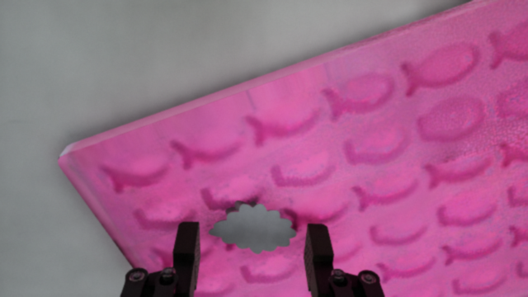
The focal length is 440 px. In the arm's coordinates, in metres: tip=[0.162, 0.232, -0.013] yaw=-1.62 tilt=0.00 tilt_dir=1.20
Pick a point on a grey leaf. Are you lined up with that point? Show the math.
Grey leaf: at (251, 223)
Where the gripper would land: (252, 230)
Offset right in the picture ≈ 0.000 m
Offset up in the picture ≈ 0.004 m
Picture right, in the arm's axes = (cos(yaw), sin(yaw)) = (cos(-1.62), sin(-1.62)) = (-0.049, -0.999)
Picture up, in the arm's axes = (-sin(yaw), cos(yaw)) = (0.999, -0.049)
Move = offset right × picture right + offset up × picture up = 0.000 × (-0.049, -0.999) + 0.004 × (0.999, -0.049) = (0.004, 0.000) m
New position = tip + move = (0.162, 0.232) + (0.004, 0.000) = (0.166, 0.232) m
Length of the move = √(0.004² + 0.000²) = 0.004 m
Lined up (within 0.02 m)? 0.004 < 0.02, so yes
